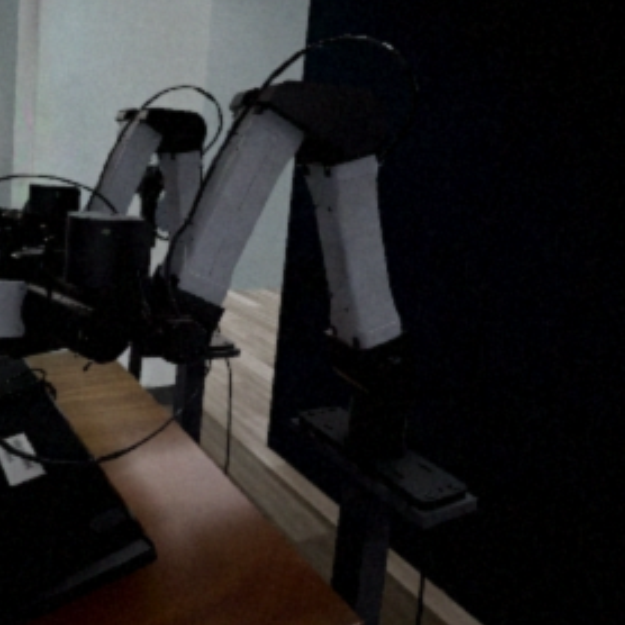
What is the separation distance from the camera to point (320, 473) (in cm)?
197.4

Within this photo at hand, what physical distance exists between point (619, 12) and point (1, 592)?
138.5 cm

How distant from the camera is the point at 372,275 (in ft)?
1.888

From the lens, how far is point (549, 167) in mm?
1284

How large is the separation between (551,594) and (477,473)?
0.865 feet

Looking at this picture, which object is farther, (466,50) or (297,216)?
(297,216)

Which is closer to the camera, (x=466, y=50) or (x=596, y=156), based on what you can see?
(x=596, y=156)

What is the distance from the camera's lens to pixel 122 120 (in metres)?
0.802

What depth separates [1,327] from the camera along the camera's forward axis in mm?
454

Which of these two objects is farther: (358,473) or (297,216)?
(297,216)

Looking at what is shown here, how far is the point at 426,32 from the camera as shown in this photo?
147.3cm

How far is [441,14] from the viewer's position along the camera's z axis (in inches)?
56.33

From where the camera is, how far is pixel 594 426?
1.293m

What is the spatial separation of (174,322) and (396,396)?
26.4cm

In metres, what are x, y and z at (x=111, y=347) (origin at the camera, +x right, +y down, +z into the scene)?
(-0.172, 0.030, 0.444)

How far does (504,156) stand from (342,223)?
961mm

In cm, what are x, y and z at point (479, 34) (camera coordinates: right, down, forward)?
(41.2, -69.8, 136.1)

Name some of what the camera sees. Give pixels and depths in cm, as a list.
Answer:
- black keyboard [66,540]: 40.9 cm
